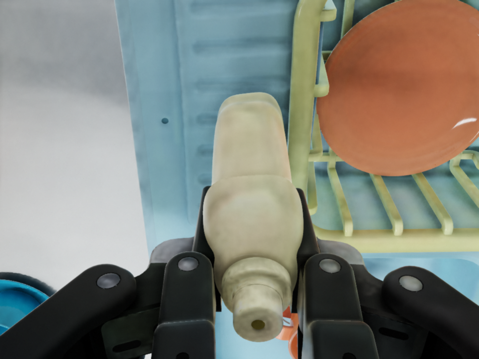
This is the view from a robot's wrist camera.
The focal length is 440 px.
Which way must you shift to be aligned with the yellow green basket at pixel 459,240: left or right? Use a full sentence.
Answer:
For alignment with the yellow green basket at pixel 459,240, the direction of travel is right.
Report the depth value at the blue plate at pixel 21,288. In m, please. Use a full sentence.
Answer:
Relative to the camera, the blue plate sits at a depth of 0.377 meters.
To get my fingers lined up with the blue plate, which way and how far do I move sideways in m? Use a full sentence.
Answer:
The TCP must translate sideways to align with the blue plate, by 0.194 meters to the left.
